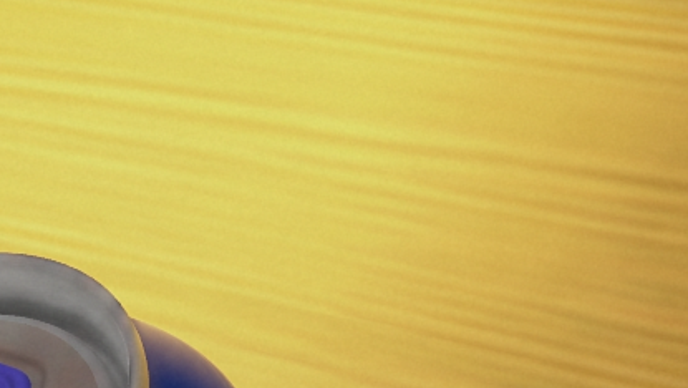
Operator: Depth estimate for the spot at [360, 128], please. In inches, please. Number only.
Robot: 18
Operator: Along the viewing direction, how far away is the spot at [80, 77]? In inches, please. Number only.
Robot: 20
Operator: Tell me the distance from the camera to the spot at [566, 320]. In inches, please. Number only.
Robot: 16
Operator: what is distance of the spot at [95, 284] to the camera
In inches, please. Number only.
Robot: 10
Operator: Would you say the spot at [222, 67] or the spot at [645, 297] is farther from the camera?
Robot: spot at [222, 67]
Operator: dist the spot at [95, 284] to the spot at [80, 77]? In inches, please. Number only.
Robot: 10
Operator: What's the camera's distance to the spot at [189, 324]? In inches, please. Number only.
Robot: 17
